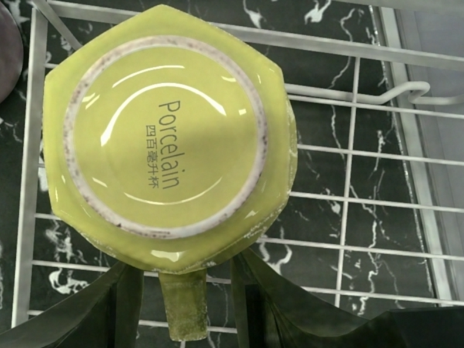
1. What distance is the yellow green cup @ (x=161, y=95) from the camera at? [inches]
3
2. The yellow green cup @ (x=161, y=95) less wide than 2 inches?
No.
